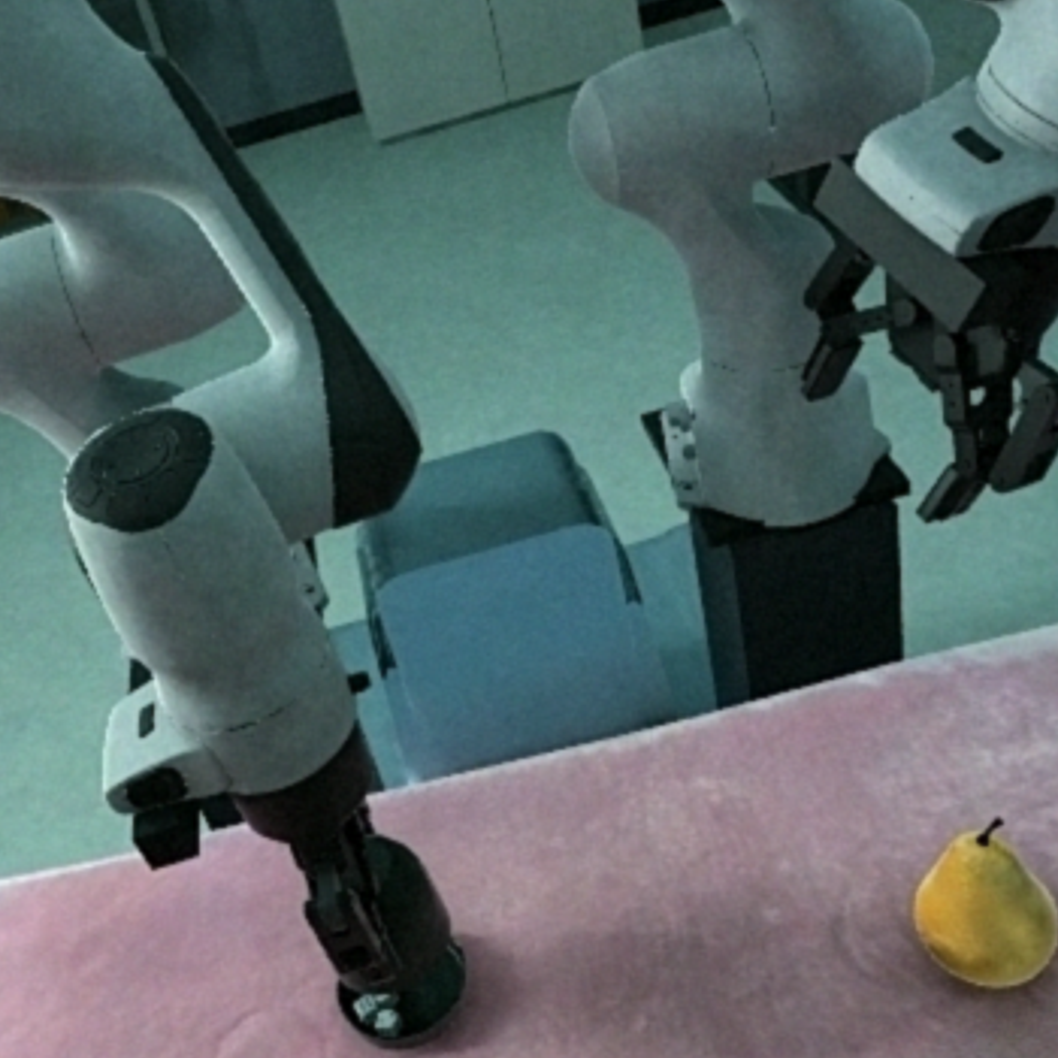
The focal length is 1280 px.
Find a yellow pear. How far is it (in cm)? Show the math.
Location: (965, 899)
Edges: (928, 950), (1038, 879)
Span in pixels = sqrt((1038 - 928)^2 + (950 - 879)^2) = 131 px
True span ≈ 7.0 cm
Depth = focal length * true span / span in pixels = 1280 * 7.0 / 131 = 68.4 cm
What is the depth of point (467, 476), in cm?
117.8
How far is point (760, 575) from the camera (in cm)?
107.1
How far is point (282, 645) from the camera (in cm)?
59.1
